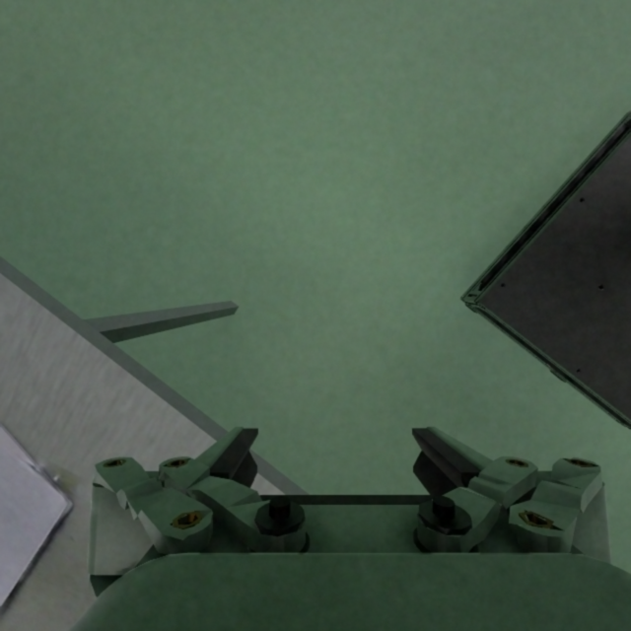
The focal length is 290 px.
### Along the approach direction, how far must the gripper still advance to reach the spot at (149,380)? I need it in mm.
254

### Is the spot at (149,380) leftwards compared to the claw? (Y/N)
Y

